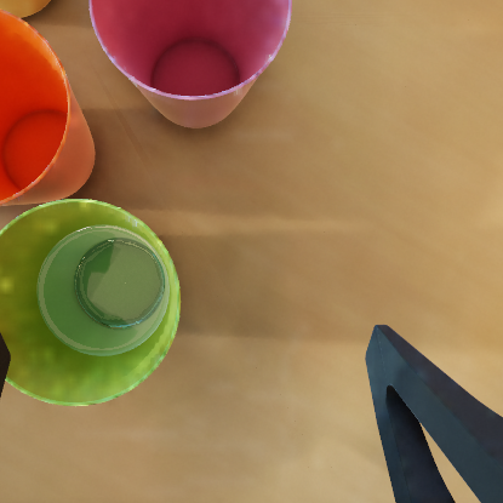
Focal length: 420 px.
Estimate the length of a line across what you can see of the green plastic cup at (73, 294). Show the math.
Actual span ~ 7.7 cm
Opposite edges: (24, 212), (131, 390)
Span in pixels = sqrt((131 - 24)**2 + (390 - 212)**2) = 208 px
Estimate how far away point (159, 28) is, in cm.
22.0
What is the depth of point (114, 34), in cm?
17.9
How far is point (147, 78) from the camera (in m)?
0.230
